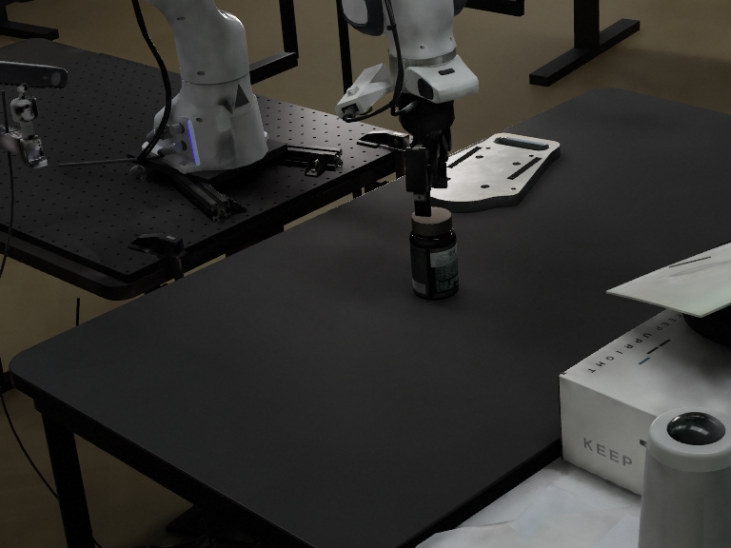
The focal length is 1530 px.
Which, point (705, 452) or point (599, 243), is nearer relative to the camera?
point (705, 452)

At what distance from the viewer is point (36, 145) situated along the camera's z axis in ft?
6.907

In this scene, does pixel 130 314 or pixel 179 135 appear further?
pixel 179 135

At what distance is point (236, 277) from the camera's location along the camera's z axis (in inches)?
86.80

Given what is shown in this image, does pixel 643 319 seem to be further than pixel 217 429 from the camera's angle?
Yes

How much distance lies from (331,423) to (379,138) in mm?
872

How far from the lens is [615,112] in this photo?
105.44 inches

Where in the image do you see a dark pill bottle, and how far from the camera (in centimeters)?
(441,260), 206.3 centimeters

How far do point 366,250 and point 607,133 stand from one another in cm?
57.1

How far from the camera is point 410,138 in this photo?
103.66 inches

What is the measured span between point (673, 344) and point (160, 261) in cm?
83.1

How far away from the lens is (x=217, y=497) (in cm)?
172.3

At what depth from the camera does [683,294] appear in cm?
169.3

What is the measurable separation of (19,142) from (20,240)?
0.313m

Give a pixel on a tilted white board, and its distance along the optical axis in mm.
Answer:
(711, 282), 1704 mm

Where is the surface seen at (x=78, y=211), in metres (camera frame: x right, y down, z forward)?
(-0.459, -0.100, 2.441)

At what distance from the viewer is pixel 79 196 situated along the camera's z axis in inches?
98.35

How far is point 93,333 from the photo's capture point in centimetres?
208.2

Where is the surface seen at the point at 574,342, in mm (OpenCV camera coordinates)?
(268, 89, 1961)
